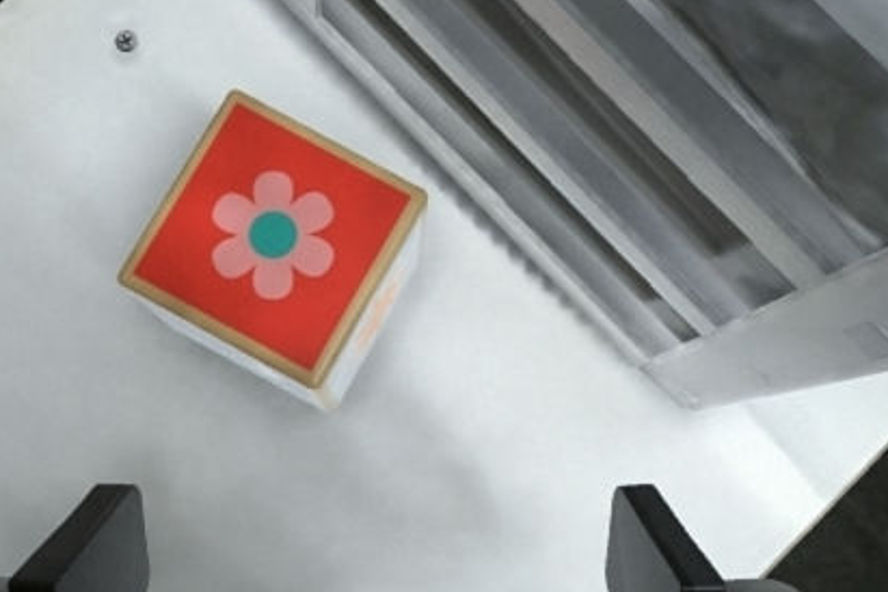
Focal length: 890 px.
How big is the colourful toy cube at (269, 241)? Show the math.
Physical size ≈ 7.0 cm
Edges: (170, 187), (392, 310)
Size in pixels = √((392 - 170)² + (310 - 187)²) = 254 px
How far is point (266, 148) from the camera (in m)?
0.22
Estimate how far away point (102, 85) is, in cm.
28.2
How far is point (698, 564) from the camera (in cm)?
12.9
